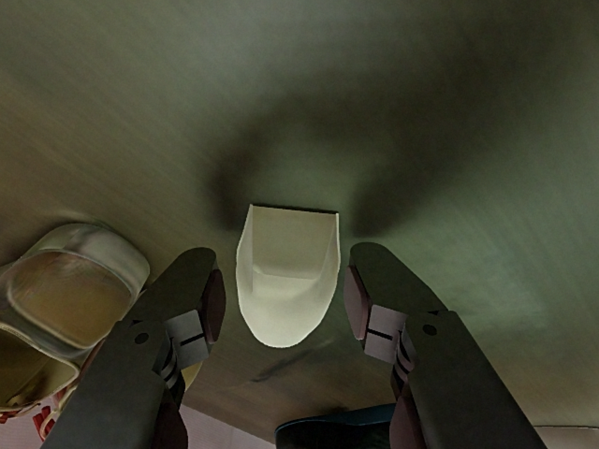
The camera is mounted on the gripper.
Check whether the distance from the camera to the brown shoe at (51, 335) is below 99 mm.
No

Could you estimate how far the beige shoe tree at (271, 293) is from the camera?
169 mm

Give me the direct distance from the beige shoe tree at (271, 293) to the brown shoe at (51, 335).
139 mm

